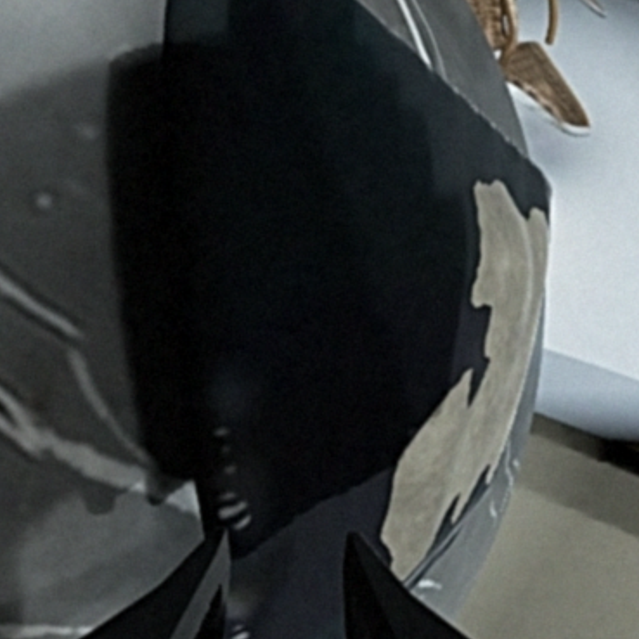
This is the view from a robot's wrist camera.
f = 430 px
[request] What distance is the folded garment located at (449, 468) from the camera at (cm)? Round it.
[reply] The folded garment located at (449, 468) sits about 15 centimetres away.
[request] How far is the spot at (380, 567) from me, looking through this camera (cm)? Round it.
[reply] Approximately 8 centimetres.
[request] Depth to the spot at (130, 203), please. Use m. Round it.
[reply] Around 0.09 metres.
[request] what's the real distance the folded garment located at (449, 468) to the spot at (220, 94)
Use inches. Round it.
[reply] I get 6 inches.
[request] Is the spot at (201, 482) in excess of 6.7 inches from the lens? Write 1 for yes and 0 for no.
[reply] 0
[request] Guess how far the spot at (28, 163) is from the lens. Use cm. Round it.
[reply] Somewhere near 7 centimetres.
